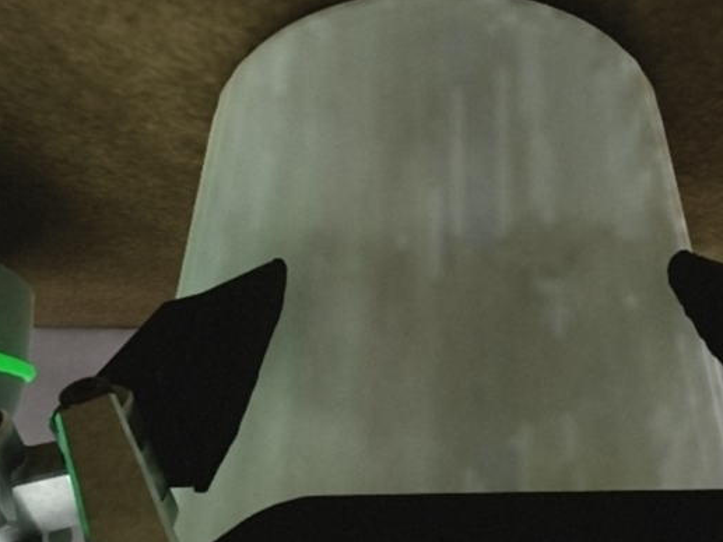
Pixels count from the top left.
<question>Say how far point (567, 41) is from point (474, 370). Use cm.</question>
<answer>11.4 cm</answer>
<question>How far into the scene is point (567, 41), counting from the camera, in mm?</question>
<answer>157 mm</answer>
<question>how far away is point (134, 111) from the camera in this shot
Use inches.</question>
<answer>9.8 in</answer>
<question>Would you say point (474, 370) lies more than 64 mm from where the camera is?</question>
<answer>yes</answer>
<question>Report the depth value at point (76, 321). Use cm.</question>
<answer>73.6 cm</answer>
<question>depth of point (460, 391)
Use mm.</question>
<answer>112 mm</answer>
